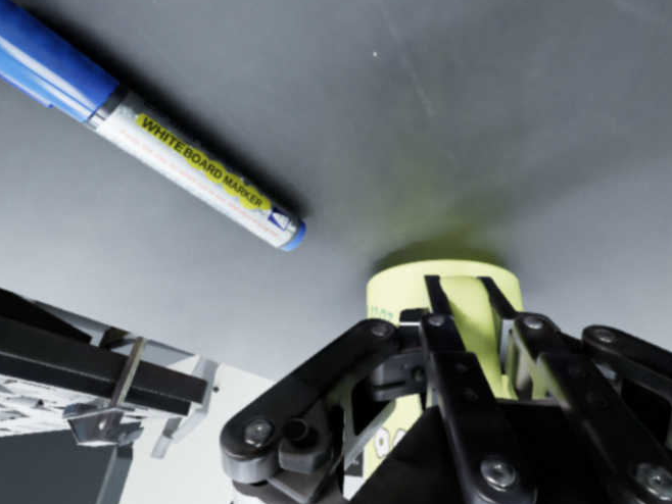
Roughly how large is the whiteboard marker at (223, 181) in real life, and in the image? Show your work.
Physical size ≈ 8.9 cm
Edges: (103, 104), (305, 234)
Size in pixels = sqrt((305 - 103)^2 + (234 - 104)^2) = 240 px
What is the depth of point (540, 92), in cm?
12.4
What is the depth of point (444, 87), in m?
0.124
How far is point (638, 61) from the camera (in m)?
0.114
